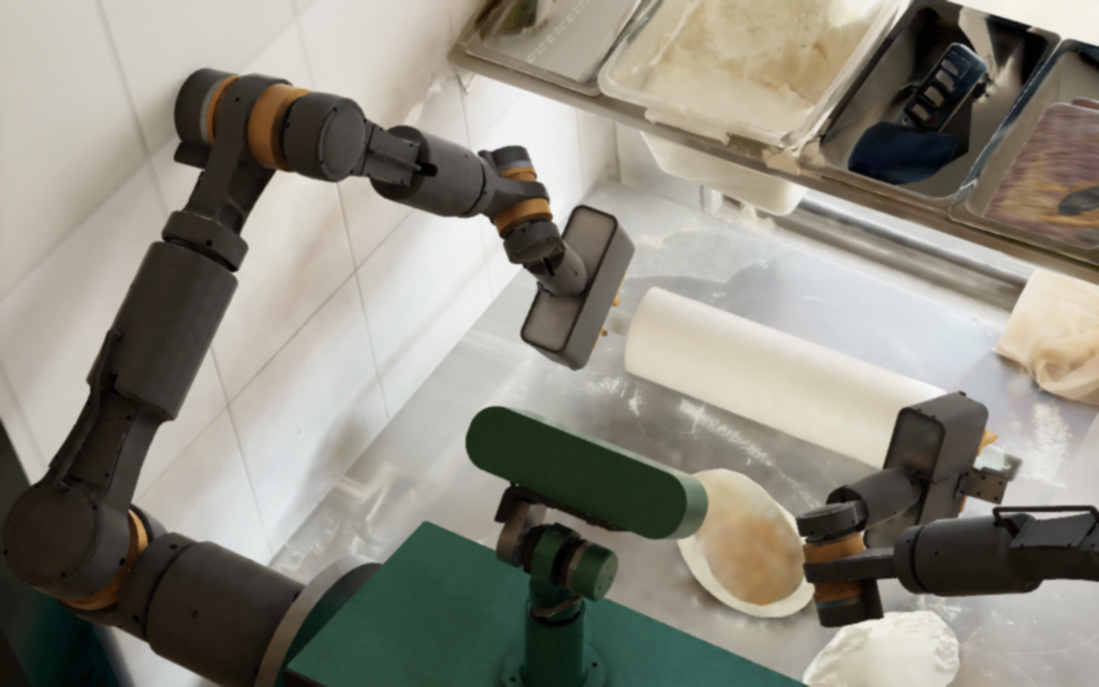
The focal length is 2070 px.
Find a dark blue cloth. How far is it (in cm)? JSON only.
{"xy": [918, 156], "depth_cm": 180.5}
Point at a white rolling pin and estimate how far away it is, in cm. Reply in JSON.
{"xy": [794, 402], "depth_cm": 199.1}
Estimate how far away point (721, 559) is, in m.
1.89
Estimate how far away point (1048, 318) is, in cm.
204.3
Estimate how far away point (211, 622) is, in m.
1.50
